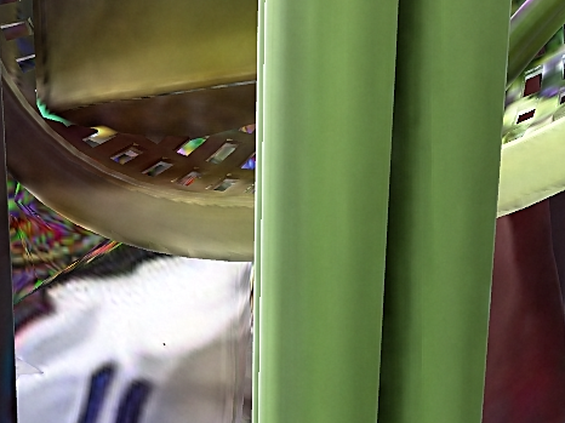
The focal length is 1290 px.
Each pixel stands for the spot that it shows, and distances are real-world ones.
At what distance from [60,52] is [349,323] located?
201mm

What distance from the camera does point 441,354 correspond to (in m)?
0.090

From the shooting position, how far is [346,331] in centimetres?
8.6

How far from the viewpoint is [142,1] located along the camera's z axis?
0.270 meters

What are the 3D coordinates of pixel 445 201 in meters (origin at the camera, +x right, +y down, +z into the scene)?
(0.011, -0.001, 0.088)

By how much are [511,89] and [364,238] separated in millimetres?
189

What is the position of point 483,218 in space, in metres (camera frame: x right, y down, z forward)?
(0.014, 0.000, 0.090)

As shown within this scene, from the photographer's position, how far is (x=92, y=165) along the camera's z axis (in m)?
0.261

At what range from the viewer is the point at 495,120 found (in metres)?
0.089

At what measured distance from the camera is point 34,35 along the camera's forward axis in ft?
0.927

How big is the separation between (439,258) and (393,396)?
0.42 inches

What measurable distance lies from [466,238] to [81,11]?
202 mm

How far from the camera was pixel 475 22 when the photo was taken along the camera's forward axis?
0.283 feet

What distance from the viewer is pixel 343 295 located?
86 mm

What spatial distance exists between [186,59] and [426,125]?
176mm

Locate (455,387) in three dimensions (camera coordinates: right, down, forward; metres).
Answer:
(0.012, 0.012, 0.091)

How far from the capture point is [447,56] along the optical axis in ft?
0.284
